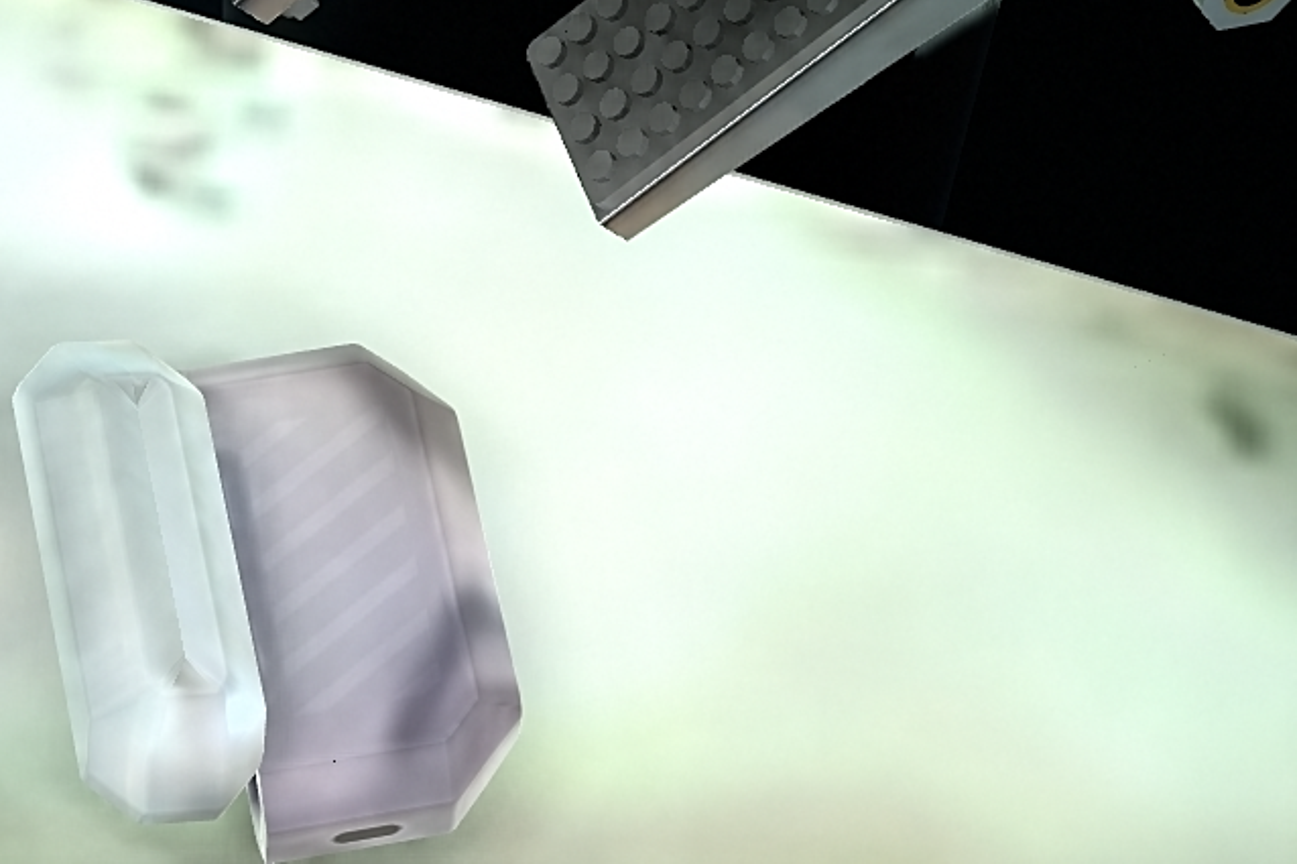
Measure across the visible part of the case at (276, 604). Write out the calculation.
Actual span ≈ 5.8 cm
Opposite edges: (232, 362), (322, 855)
Span in pixels = √((322 - 232)² + (855 - 362)²) = 501 px
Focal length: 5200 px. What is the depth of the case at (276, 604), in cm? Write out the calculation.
Distance from the camera = focal length · actual span / span in pixels = 5200 · 5.8 / 501 = 60.2 cm
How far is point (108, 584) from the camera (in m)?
0.564
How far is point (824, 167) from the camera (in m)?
0.972
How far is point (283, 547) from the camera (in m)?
0.583
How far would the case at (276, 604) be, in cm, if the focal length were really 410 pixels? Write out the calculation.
Distance from the camera = focal length · actual span / span in pixels = 410 · 5.8 / 501 = 4.7 cm
